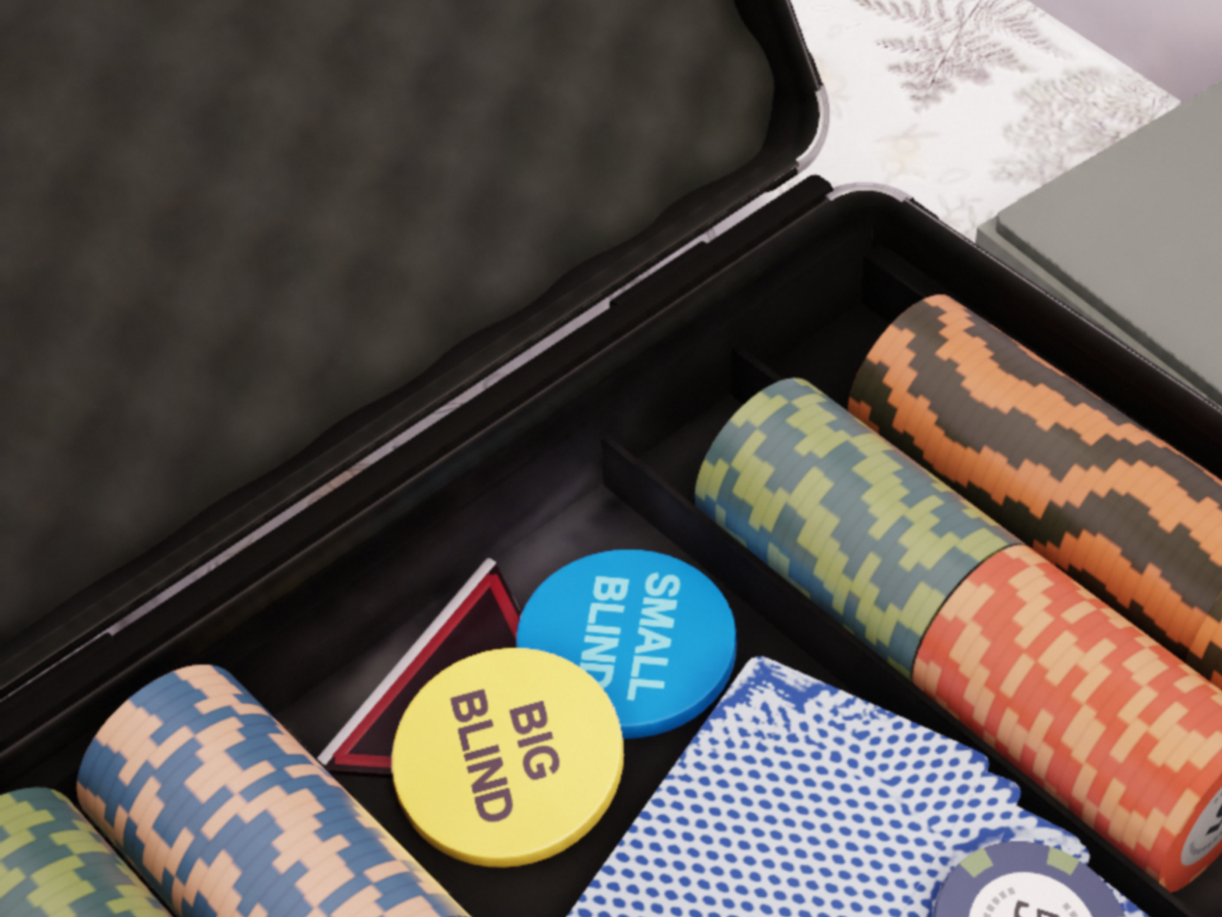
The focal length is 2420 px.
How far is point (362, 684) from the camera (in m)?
0.537
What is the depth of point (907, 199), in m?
0.602
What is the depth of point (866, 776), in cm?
49.9
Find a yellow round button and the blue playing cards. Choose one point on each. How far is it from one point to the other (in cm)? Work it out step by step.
Yellow round button: pixel (484, 787), depth: about 50.9 cm
Blue playing cards: pixel (753, 865), depth: about 48.4 cm
Difference across the image: about 5.7 cm
Depth difference = 50.9 - 48.4 = 2.5 cm
Straight-line distance = sqrt(difference across the image^2 + depth difference^2) = sqrt(5.7^2 + 2.5^2) = 6.2 cm
